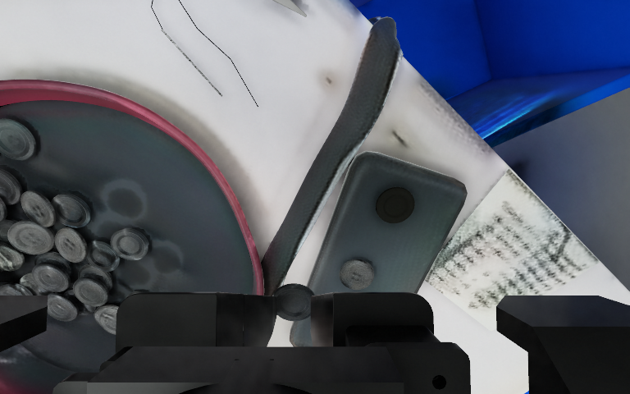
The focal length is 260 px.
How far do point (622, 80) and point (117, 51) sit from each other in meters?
0.741

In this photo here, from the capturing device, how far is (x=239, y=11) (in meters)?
0.141

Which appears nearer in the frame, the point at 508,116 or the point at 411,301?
the point at 411,301

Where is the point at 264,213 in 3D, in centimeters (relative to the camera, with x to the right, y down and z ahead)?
(-3.5, 1.2, 18.1)

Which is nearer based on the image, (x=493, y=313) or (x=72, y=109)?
(x=72, y=109)

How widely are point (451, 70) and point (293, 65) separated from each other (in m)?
0.867

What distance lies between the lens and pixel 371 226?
6.92 inches

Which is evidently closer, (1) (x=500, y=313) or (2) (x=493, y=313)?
(1) (x=500, y=313)

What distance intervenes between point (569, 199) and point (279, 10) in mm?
1292

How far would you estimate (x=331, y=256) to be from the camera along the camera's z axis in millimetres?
183

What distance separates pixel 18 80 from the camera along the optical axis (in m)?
0.137

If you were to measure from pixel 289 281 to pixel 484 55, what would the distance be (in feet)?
3.148

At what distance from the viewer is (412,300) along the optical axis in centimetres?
7.5

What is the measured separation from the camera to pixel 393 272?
18.8 centimetres

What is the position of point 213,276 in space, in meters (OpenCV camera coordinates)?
(-0.075, 0.058, 0.193)

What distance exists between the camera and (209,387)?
3.9 cm

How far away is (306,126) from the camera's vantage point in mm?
161

